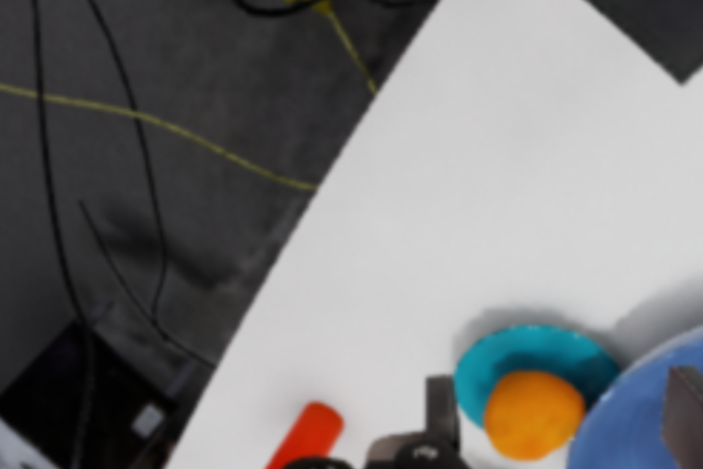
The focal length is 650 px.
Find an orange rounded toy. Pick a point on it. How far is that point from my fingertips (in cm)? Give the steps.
Where the fingertips would meet: at (562, 392), depth: about 16.6 cm
Orange rounded toy: at (521, 430), depth: about 34.3 cm
Ahead = object depth - fingertip depth = 34.3 - 16.6 = 17.7 cm
Right of the fingertips: about 1.6 cm
Down from the fingertips: about 3.8 cm
Distance = sqrt(ahead^2 + right^2 + down^2) = sqrt(17.7^2 + 1.6^2 + 3.8^2) = 18.2 cm
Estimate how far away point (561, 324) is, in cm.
35.3
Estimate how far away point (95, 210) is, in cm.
158.8
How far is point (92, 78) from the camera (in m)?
1.313
